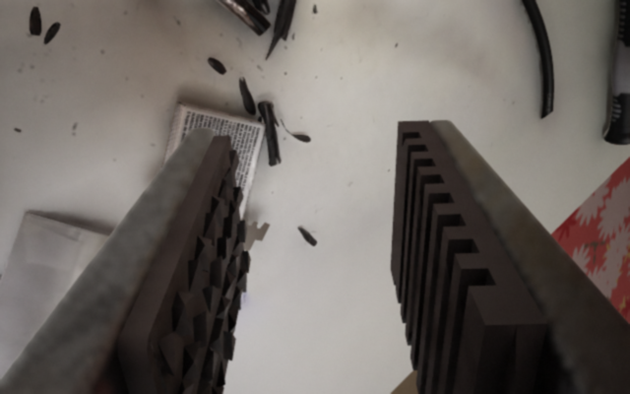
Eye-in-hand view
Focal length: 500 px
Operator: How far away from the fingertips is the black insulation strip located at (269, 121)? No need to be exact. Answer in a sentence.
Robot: The black insulation strip located at (269, 121) is located 10 centimetres from the end effector's fingertips.
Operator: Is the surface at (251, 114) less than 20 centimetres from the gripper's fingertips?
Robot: Yes.
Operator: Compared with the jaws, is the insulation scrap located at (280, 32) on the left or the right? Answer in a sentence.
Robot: To center on the insulation scrap located at (280, 32), the arm must translate left.
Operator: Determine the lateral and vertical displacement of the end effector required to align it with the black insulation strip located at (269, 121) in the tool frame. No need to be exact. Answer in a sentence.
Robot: The sideways and vertical offset from the gripper's axis to the black insulation strip located at (269, 121) is 2 centimetres to the left and 2 centimetres down.
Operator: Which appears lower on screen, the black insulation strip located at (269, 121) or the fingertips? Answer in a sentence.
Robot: In the image, the fingertips appear lower than the black insulation strip located at (269, 121).
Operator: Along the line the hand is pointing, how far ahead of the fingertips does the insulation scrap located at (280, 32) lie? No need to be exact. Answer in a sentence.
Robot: The along-axis distance from the fingertips to the insulation scrap located at (280, 32) works out to 10 centimetres.
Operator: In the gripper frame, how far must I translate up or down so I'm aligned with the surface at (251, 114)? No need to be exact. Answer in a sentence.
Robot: The TCP, moving up or down in the gripper's own frame to center on the surface at (251, 114), needs to go 2 centimetres down.
